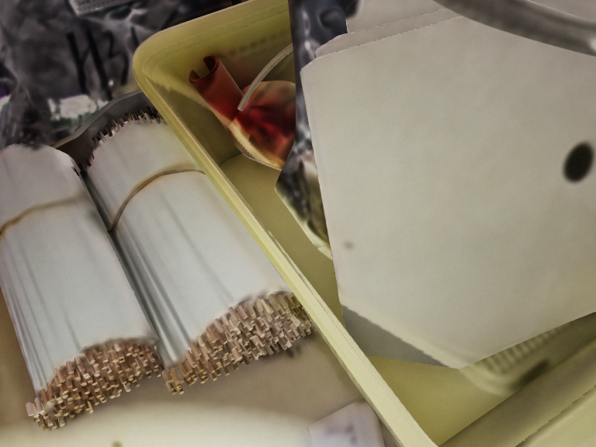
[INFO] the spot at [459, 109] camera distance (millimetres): 175
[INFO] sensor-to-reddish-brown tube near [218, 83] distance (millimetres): 255
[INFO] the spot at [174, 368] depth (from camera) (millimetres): 212
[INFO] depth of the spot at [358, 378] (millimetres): 170
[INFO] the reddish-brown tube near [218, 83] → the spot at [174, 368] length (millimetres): 120
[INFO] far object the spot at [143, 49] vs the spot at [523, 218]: spot at [143, 49]
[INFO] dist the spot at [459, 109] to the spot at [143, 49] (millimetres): 139
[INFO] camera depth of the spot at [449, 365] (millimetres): 225
